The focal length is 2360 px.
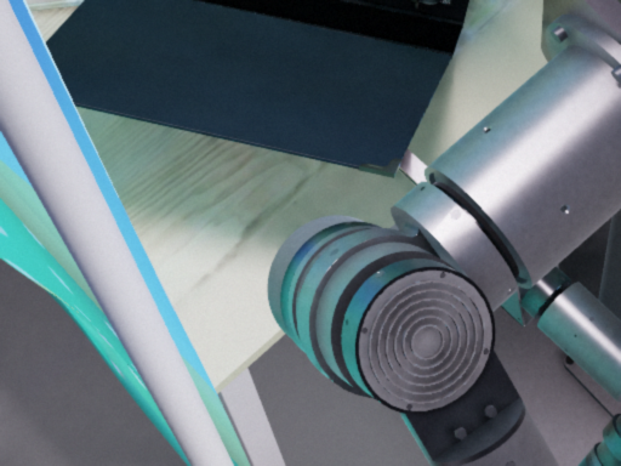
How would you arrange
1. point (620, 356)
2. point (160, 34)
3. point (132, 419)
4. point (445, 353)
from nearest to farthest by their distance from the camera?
point (445, 353) → point (620, 356) → point (160, 34) → point (132, 419)

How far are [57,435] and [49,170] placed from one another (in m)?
1.973

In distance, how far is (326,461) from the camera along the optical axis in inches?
107.47

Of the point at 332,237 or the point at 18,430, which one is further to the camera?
the point at 18,430

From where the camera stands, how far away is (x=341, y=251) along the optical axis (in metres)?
1.479

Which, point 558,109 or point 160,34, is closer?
point 558,109

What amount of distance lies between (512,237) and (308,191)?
23.38 inches

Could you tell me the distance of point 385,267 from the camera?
1443 millimetres

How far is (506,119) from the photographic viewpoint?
1.496m

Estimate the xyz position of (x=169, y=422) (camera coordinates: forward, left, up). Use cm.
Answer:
(119.2, 7.1, -9.6)

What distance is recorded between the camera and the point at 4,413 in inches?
109.24

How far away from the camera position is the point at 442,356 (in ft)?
4.741

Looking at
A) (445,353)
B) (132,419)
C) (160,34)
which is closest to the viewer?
(445,353)

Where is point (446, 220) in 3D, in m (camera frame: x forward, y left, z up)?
(1.472, -0.085, 0.008)

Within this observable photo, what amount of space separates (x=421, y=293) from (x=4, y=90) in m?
0.712

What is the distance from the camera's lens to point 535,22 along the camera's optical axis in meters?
2.081

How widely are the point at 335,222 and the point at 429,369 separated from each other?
5.95 inches

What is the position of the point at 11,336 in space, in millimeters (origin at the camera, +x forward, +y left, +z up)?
(2802, 355, -123)

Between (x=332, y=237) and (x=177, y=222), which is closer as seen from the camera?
(x=332, y=237)

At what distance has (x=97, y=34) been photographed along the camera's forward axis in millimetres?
1990

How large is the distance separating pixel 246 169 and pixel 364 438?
2.450ft

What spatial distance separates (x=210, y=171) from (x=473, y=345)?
2.130 feet

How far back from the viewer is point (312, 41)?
6.675ft
